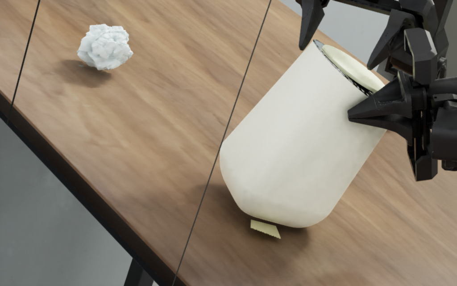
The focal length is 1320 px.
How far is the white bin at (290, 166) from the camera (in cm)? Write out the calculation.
Physical size ~ 22.8 cm
Edges: (245, 212), (370, 71)
Size in pixels = sqrt((370 - 245)**2 + (212 - 71)**2) = 188 px
Distance from the camera = focal length * physical size / size in pixels = 1320 * 22.8 / 188 = 160.1 cm
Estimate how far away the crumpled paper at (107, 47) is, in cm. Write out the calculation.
Physical size ~ 7.2 cm
Edges: (79, 47), (129, 47)
Size in pixels = 129 - 79 = 50 px
Distance from the camera = focal length * physical size / size in pixels = 1320 * 7.2 / 50 = 190.1 cm
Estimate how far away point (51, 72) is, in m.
1.826
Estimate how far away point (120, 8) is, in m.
2.111
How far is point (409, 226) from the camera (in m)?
1.745
